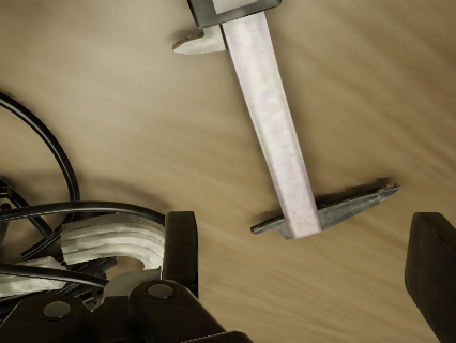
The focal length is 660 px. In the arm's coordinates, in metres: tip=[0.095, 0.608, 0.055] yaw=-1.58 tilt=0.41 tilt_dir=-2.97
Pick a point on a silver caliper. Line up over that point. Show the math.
Silver caliper: pixel (260, 75)
Going straight down, the gripper lands at: (247, 41)
Offset right in the image ≈ 0.006 m
Offset up in the image ≈ -0.015 m
Image right, in the arm's axes = (cos(yaw), sin(yaw)) = (cos(-1.58), sin(-1.58)) = (-0.009, -1.000)
Image up, in the arm's axes = (-sin(yaw), cos(yaw)) = (1.000, -0.009)
Move = offset right × image right + offset up × image up = 0.006 × (-0.009, -1.000) + (-0.015) × (1.000, -0.009) = (-0.015, -0.006) m
New position = tip + move = (0.095, 0.608) + (-0.015, -0.006) = (0.080, 0.602) m
Distance to move = √((-0.015)² + (-0.006)²) = 0.016 m
Lined up before moving (within 0.02 m)? 0.016 < 0.02, so yes
